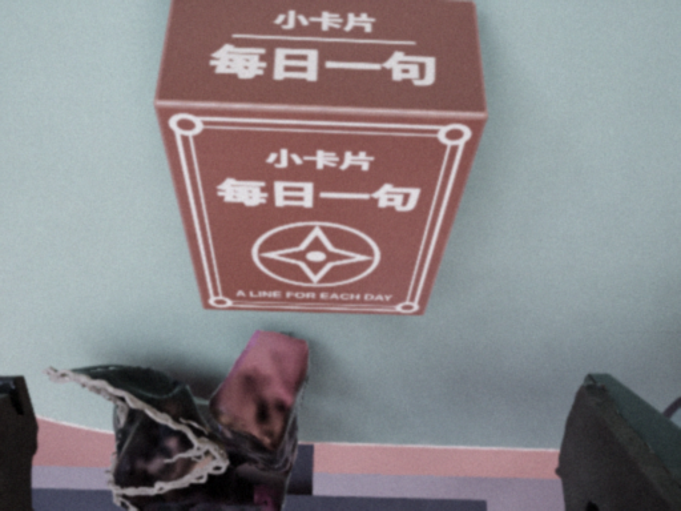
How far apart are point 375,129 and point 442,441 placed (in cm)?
19.9

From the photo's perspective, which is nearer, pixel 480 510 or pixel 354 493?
pixel 480 510

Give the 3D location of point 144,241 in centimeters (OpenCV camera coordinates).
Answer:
(-4.0, -0.3, 15.7)

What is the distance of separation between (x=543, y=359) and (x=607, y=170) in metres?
0.09

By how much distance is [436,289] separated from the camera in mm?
174

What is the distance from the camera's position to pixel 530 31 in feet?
0.35

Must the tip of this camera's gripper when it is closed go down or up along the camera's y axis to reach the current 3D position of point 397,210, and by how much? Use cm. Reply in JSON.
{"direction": "up", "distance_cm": 2.5}

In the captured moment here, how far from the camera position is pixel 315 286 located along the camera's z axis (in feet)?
0.42

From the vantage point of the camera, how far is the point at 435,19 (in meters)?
0.10

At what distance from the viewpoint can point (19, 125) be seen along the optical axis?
0.13m

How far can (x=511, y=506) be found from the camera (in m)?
1.87

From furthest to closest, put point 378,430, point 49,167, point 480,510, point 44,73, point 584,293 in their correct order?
point 480,510 > point 378,430 > point 584,293 > point 49,167 > point 44,73

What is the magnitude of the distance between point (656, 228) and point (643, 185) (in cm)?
1.6

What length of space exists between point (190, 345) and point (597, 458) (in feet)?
0.46

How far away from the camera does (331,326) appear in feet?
0.63

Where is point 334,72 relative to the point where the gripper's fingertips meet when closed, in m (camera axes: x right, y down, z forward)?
(0.004, -0.041, 0.004)

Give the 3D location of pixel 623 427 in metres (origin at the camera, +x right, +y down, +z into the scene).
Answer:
(0.027, 0.016, 0.074)

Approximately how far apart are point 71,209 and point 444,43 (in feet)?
0.27

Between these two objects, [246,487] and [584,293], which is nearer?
[584,293]

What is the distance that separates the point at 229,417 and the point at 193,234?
7.2cm

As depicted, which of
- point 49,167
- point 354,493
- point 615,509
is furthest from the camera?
point 354,493

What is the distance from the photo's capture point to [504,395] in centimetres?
23.3

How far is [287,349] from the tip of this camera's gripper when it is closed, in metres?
0.10

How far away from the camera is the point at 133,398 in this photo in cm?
17.4

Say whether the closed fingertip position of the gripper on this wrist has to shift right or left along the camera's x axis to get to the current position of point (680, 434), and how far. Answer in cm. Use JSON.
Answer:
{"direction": "right", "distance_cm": 3.7}

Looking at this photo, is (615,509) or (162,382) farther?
(162,382)

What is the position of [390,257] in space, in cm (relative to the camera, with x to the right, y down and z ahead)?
(0.8, 0.0, 12.1)
